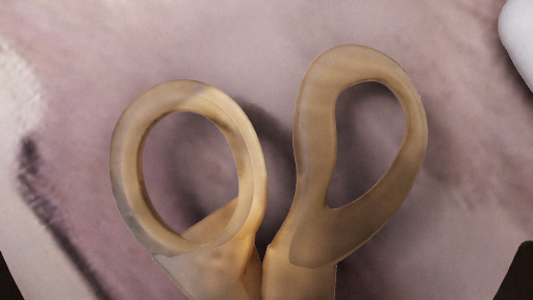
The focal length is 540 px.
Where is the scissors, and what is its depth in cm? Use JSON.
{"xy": [306, 234], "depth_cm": 14.9}
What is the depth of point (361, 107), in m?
0.188
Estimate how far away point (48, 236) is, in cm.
17.9
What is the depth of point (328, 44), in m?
0.185
